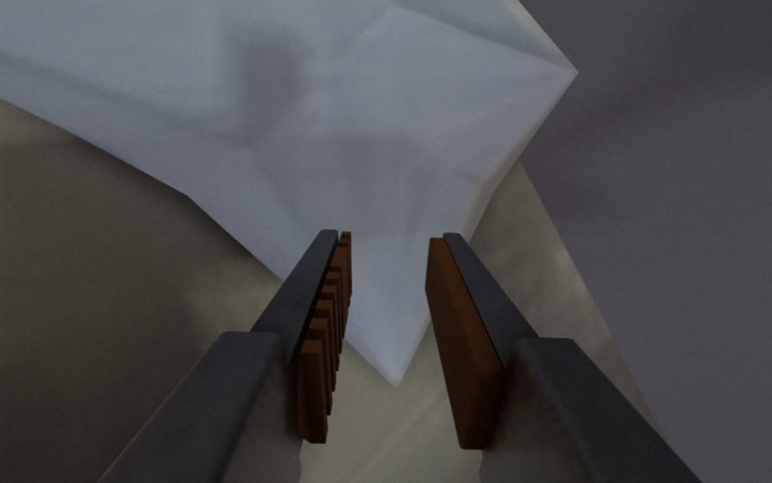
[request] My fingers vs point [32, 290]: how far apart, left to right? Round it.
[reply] 0.11 metres left
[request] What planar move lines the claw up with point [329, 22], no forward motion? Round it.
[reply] 0.03 metres left, then 0.07 metres up
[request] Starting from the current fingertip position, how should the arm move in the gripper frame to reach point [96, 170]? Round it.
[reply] 0.10 metres left, then 0.01 metres up, then 0.04 metres forward
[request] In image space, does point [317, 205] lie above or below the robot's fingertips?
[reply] above
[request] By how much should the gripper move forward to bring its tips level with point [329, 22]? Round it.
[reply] ~0.11 metres
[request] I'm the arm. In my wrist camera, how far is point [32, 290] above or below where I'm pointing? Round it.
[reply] 0.02 metres down
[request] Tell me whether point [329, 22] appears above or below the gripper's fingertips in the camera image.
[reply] above
